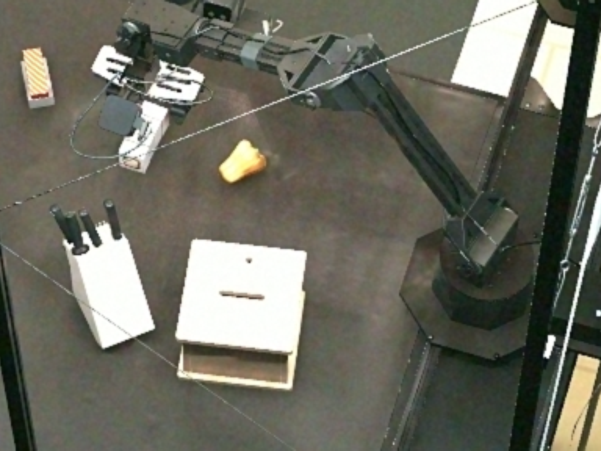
Could you tell me how far apart the yellow bell pepper near (x=237, y=165) and the knife near (x=89, y=227) really are? Round it.
Roughly 0.3 metres

Can you tell me which is farther away, the yellow bell pepper near (x=237, y=165) or pixel (x=537, y=71)?
Pixel (x=537, y=71)

the depth at the wooden box near (x=244, y=313)? Round it.
Roughly 3.1 metres

Where along the depth axis is pixel (x=130, y=232), counting from the camera? Round it.
Roughly 3.3 metres

